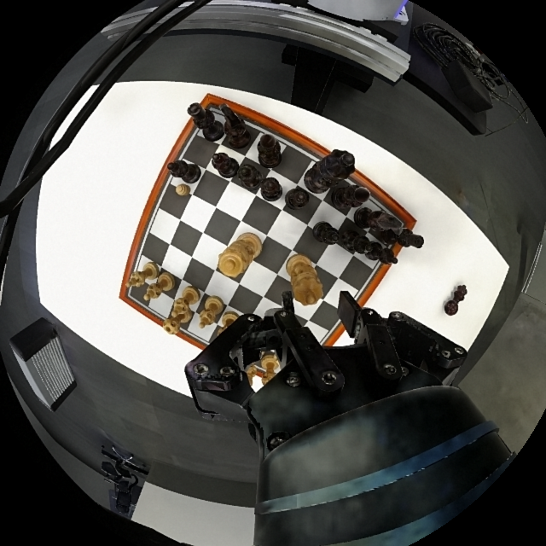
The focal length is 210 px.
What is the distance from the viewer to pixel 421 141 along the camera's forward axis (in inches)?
33.00

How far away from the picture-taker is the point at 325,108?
2.693 feet

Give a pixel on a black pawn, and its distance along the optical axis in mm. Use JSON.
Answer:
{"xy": [248, 174], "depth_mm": 198}

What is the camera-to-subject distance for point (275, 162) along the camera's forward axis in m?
0.236

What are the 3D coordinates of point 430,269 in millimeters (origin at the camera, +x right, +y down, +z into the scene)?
(282, -7, 303)

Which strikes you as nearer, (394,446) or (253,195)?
(394,446)

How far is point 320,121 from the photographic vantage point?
0.241 metres

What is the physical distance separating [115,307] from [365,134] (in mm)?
1237

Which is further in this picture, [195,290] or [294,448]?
[195,290]

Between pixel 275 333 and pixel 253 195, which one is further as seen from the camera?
pixel 253 195

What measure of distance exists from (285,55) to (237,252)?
107.0 centimetres

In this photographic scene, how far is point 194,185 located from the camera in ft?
0.829

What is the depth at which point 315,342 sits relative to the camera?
0.088 m

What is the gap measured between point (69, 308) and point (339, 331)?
604 millimetres

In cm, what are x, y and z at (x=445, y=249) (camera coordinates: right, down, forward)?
(31.7, -4.3, 29.2)

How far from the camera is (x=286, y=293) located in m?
0.157

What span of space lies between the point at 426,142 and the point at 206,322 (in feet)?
4.666

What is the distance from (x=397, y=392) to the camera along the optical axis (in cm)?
6.2
